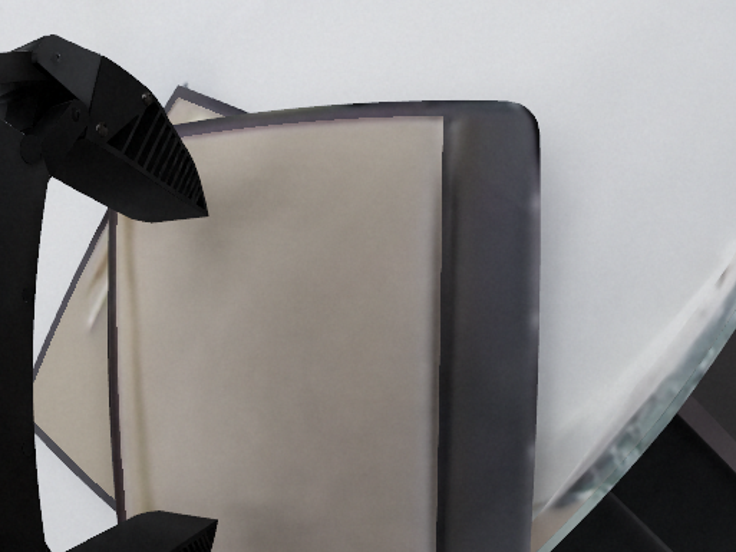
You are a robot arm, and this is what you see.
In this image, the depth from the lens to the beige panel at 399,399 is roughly 16.7 centimeters.
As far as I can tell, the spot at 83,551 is 11.3 centimeters from the camera.
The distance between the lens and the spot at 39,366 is 22.4 centimeters.
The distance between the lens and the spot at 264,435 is 17.3 centimeters.
